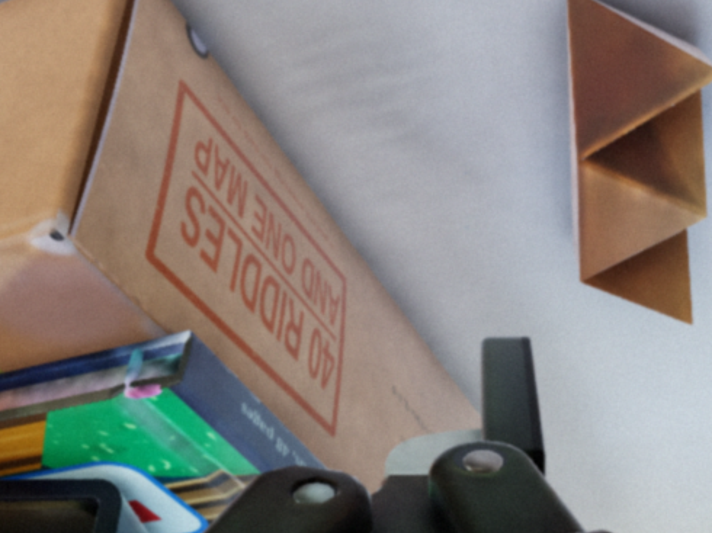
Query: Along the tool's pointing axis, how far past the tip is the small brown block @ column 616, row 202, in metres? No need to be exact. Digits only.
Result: 0.02
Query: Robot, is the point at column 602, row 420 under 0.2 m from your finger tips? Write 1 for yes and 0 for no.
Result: 1
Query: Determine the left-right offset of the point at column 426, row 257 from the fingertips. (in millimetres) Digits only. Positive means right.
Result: -39
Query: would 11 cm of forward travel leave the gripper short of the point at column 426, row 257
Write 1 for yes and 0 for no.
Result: 0
